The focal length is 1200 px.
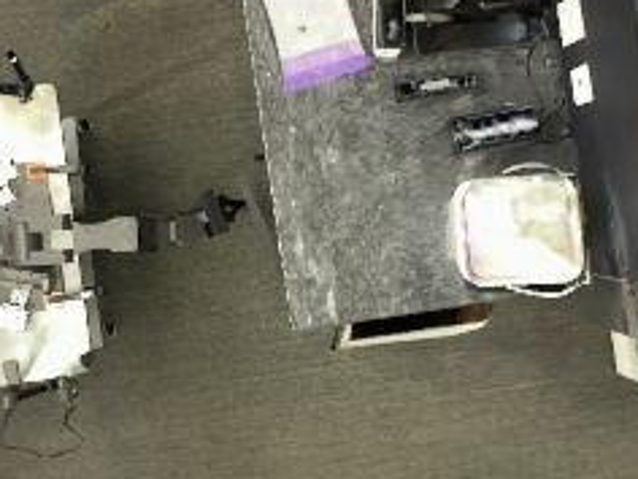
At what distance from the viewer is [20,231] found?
2186 mm

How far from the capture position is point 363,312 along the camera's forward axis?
239.7cm

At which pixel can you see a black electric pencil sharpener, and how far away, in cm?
(514,120), 230.3 cm

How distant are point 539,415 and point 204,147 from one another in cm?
116.5

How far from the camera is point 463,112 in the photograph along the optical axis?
7.865 ft

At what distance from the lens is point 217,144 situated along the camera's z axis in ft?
10.614

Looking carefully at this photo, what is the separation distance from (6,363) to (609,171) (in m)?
1.255

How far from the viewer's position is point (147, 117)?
3.225m

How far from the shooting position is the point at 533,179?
215.7cm

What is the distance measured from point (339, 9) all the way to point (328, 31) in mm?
48

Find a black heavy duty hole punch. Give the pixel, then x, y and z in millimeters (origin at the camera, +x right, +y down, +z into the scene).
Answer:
[501,12], at (349, -434, 2277)

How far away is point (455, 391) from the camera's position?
3.280 m

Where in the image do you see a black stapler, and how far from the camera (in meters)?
(452, 82), 2.349 meters

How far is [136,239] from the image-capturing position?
2.344 metres

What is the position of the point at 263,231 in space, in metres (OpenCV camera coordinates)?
(-0.112, -0.017, 2.423)

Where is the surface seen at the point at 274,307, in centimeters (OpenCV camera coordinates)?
(-12.0, 18.2, 325.2)

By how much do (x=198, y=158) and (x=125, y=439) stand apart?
2.552 feet
